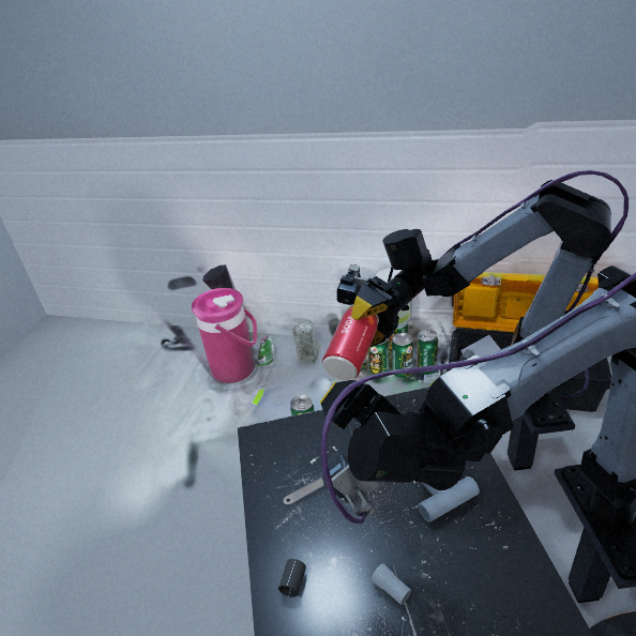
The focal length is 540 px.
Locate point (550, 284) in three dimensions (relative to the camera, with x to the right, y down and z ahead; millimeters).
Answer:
(402, -58, 943)

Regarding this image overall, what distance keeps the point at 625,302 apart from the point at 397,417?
0.27 metres

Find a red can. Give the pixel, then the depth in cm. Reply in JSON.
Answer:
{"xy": [357, 338], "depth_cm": 94.5}

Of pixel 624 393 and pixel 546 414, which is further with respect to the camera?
pixel 546 414

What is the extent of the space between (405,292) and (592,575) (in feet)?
1.90

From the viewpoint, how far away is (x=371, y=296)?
38.21 inches

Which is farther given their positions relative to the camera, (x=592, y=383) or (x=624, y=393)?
(x=592, y=383)

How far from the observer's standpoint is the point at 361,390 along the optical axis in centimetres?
68.5

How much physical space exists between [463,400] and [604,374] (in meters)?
0.92

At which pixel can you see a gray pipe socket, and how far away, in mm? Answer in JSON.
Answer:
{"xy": [293, 568], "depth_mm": 828}

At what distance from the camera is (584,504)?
88.1cm

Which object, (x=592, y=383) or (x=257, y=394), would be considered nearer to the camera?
(x=592, y=383)

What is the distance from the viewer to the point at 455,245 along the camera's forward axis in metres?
1.02

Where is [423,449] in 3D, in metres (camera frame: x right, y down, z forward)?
(0.113, 0.140, 0.580)

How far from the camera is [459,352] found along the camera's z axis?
4.870 ft

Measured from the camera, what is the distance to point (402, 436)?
1.824 ft

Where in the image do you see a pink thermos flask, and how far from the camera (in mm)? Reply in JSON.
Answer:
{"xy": [221, 344], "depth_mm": 1473}

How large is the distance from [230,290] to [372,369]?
0.45 m

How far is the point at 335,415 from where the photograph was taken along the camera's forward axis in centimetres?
68.7

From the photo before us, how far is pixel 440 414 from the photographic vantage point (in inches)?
23.24
